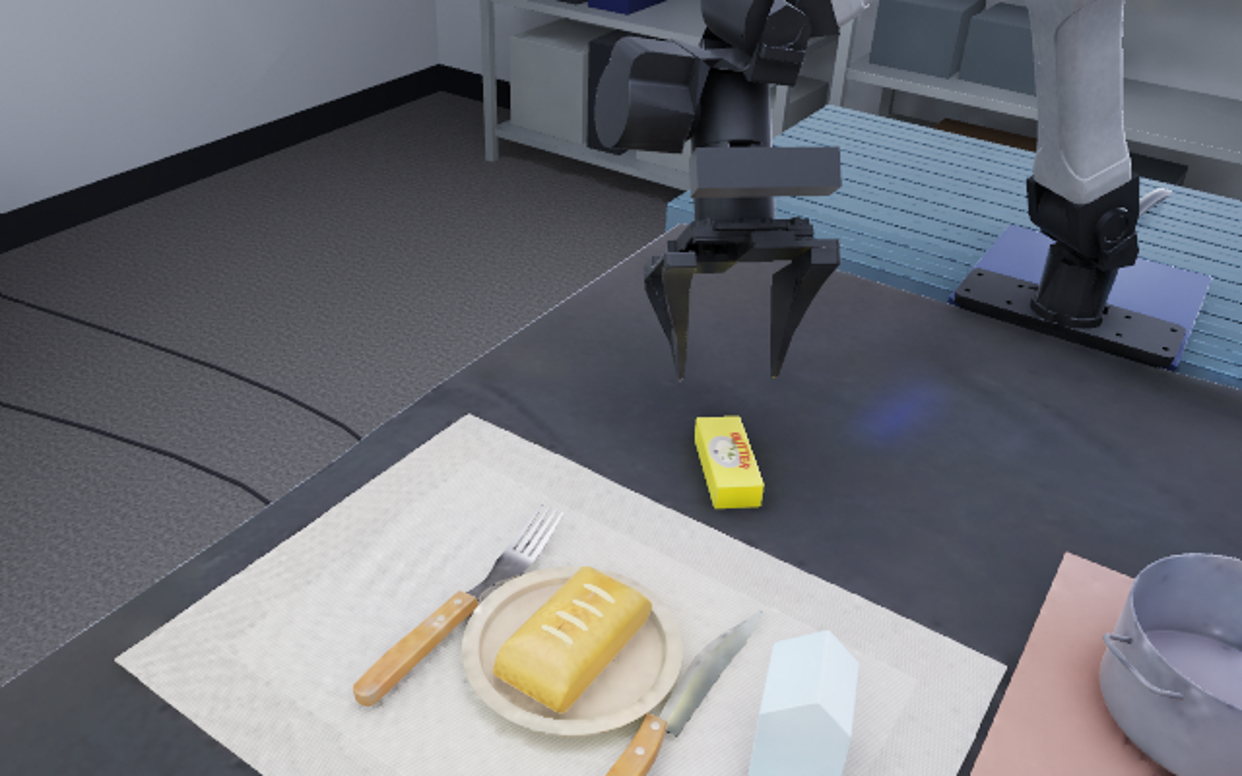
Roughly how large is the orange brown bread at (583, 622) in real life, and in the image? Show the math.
True span ~ 8.8 cm
Opposite edges: (522, 692), (620, 582)
Apparent span = sqrt((620 - 522)**2 + (692 - 582)**2) = 147 px
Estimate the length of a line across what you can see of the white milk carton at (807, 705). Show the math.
True span ~ 4.6 cm
Opposite edges: (762, 698), (853, 713)
Apparent span = sqrt((853 - 762)**2 + (713 - 698)**2) = 92 px
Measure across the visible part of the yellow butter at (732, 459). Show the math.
True span ~ 3.9 cm
Opposite edges: (702, 469), (752, 454)
Apparent span = sqrt((752 - 702)**2 + (469 - 454)**2) = 52 px
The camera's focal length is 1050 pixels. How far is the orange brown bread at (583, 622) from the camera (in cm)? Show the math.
Distance = focal length * true span / apparent span = 1050 * 8.8 / 147 = 62.9 cm
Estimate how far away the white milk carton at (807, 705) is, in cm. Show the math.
Distance = focal length * true span / apparent span = 1050 * 4.6 / 92 = 52.5 cm
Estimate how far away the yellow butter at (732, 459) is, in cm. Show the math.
Distance = focal length * true span / apparent span = 1050 * 3.9 / 52 = 78.8 cm
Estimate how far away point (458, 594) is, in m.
0.650
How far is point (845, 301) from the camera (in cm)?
101.3
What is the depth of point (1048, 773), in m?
0.525
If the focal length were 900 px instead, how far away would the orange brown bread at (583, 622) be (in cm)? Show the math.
Distance = focal length * true span / apparent span = 900 * 8.8 / 147 = 53.9 cm
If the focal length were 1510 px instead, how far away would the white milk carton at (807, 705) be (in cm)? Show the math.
Distance = focal length * true span / apparent span = 1510 * 4.6 / 92 = 75.5 cm
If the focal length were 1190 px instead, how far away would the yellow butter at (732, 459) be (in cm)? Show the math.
Distance = focal length * true span / apparent span = 1190 * 3.9 / 52 = 89.2 cm
